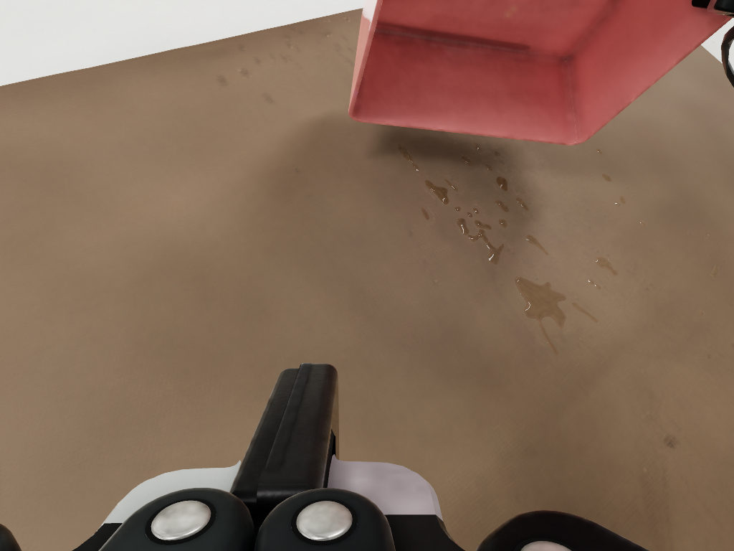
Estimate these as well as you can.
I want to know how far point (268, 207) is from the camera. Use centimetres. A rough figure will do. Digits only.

44

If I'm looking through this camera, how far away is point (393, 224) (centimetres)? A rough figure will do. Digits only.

47

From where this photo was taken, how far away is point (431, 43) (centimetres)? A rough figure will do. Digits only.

47

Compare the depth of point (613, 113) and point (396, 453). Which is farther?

point (613, 113)

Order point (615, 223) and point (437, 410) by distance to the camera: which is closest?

point (437, 410)

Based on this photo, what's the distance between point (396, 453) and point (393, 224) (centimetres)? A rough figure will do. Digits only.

21

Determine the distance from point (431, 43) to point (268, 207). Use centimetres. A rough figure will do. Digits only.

23

